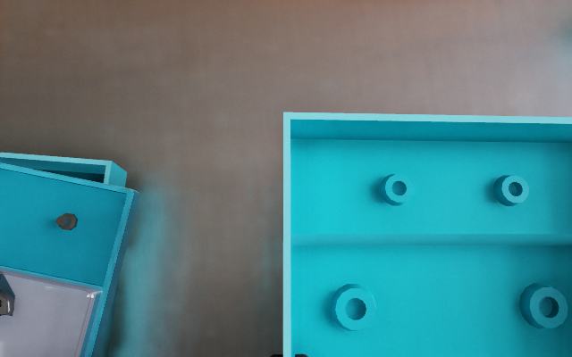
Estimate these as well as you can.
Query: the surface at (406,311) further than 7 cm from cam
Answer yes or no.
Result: Yes.
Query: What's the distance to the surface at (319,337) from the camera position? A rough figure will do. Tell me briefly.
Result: Maybe 11 cm.
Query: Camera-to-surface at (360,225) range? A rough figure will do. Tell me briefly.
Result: About 11 cm from the camera.
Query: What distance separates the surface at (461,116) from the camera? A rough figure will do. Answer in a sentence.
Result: I'd say 10 cm.
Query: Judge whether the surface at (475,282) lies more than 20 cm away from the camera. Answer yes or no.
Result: No.
